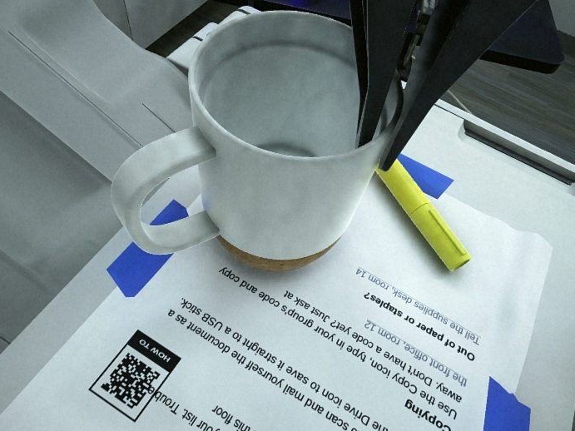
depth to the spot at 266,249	0.212 m
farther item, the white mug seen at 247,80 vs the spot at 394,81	the white mug seen at 247,80
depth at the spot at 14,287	0.303 m
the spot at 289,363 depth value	0.231 m
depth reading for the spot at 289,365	0.230 m
